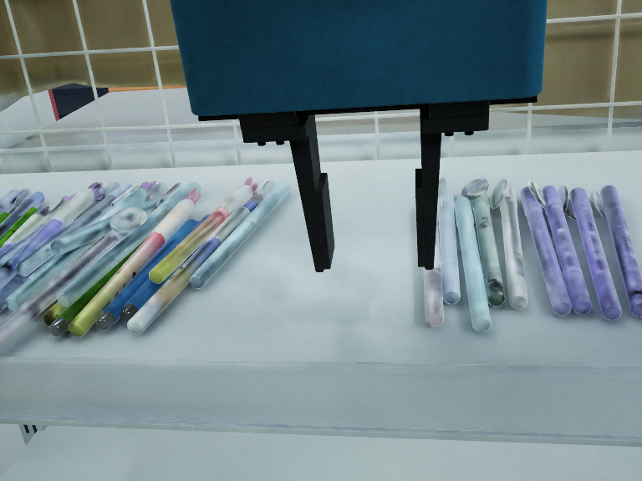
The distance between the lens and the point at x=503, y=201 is 0.44 m.
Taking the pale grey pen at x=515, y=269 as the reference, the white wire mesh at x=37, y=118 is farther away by 0.27 m.
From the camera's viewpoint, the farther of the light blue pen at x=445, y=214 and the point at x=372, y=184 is the point at x=372, y=184.
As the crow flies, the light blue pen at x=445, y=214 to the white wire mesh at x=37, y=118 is 0.40 m.
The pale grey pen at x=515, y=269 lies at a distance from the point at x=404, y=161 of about 0.22 m.
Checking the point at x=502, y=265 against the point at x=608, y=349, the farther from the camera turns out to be the point at x=502, y=265.
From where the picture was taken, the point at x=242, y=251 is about 0.43 m away.
